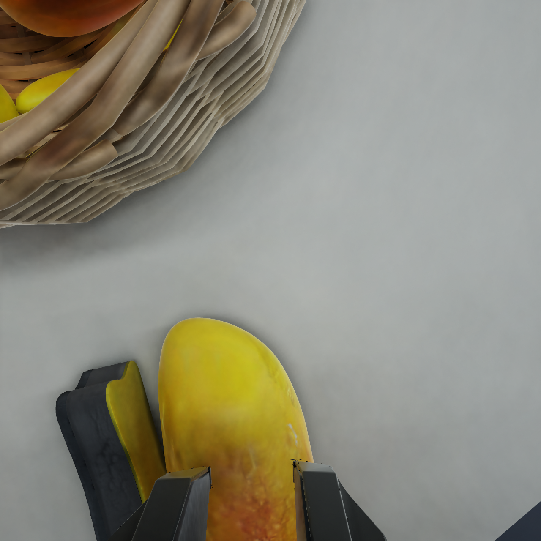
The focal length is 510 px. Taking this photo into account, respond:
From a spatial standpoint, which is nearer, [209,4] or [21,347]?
[209,4]

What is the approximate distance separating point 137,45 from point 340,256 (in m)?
0.126

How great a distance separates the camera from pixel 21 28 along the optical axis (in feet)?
0.573

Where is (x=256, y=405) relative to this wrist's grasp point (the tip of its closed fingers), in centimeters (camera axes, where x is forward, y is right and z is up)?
(2.6, -0.1, 1.0)

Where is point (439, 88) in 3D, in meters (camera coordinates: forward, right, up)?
(0.187, 0.062, 0.066)

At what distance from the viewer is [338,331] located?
0.202m

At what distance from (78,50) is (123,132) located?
3.82 inches

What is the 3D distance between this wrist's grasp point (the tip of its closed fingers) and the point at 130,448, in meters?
0.062

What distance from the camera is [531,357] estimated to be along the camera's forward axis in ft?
0.663

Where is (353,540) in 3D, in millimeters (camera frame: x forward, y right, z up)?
(95, 15, -50)

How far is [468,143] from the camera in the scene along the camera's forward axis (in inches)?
7.48

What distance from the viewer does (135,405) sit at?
192 millimetres

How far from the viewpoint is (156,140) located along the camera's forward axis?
0.121 meters

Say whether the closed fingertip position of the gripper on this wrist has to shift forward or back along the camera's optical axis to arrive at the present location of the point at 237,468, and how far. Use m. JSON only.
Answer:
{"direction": "forward", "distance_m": 0.023}

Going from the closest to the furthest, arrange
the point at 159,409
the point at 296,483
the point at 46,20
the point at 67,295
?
the point at 296,483, the point at 46,20, the point at 159,409, the point at 67,295

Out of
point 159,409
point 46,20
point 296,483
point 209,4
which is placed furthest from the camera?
point 159,409

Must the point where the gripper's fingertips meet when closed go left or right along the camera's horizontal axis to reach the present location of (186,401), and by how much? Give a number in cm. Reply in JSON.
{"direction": "left", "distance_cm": 2.4}

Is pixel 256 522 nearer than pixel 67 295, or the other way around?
pixel 256 522

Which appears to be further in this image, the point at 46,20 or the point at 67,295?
the point at 67,295

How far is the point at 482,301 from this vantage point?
0.199 metres

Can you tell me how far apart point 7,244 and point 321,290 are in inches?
4.84

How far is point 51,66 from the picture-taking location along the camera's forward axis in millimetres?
175

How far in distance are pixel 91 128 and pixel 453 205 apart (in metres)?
0.144

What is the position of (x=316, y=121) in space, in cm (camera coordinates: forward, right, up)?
(19.0, 1.7, 5.5)

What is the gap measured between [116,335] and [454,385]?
0.136 metres

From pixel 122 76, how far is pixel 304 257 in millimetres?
120

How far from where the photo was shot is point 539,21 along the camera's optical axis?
183 millimetres
